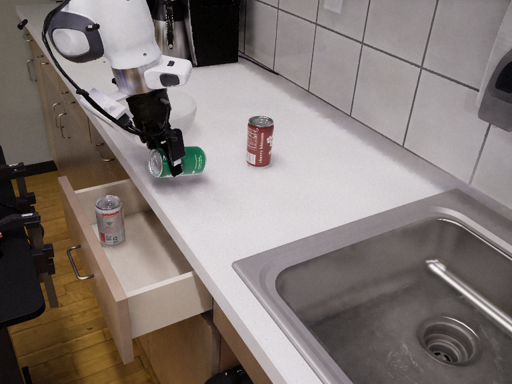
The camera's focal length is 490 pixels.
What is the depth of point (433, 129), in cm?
112.8
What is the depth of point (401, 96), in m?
1.19
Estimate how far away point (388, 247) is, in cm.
94.2
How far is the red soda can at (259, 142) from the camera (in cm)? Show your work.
Actual size ≈ 11.5 cm
Edge pixels: (258, 168), (261, 116)
Size in pixels = √((261 - 258)² + (168 - 116)²) = 52 px
Distance from the camera = focal length · actual size / size in pixels = 490 · 11.5 / 52 = 108.4 cm
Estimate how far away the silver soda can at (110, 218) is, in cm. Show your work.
Actual size ≈ 11.4 cm
Edge pixels: (107, 195), (114, 246)
Size in pixels = √((114 - 107)² + (246 - 195)²) = 51 px
Distance from the camera = focal length · actual size / size in pixels = 490 · 11.4 / 51 = 109.5 cm
